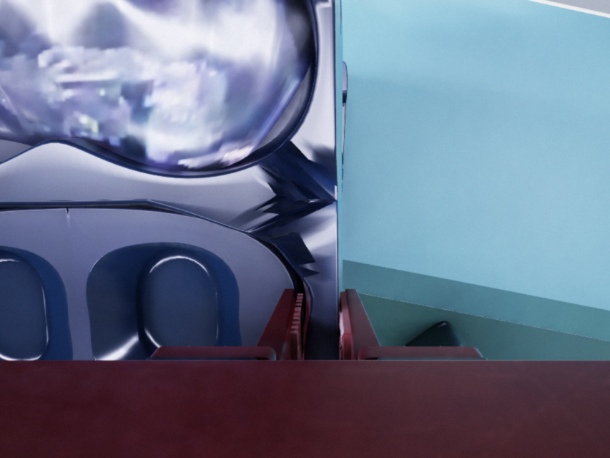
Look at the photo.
the spot at pixel (337, 236) depth (from camera): 16.3 centimeters.
Euclidean the spot at pixel (521, 440)–the spot at pixel (365, 210): 52.5 centimeters.
estimated depth of the spot at pixel (525, 51): 56.1 centimeters.
range to the spot at pixel (521, 440): 7.2 centimeters.
lens-to-spot at pixel (328, 72) distance: 16.7 centimeters.
deeper of the spot at pixel (448, 303) and the spot at pixel (154, 390): The spot at pixel (448, 303).
the spot at pixel (328, 72) ↔ the spot at pixel (337, 236) distance: 5.2 centimeters.
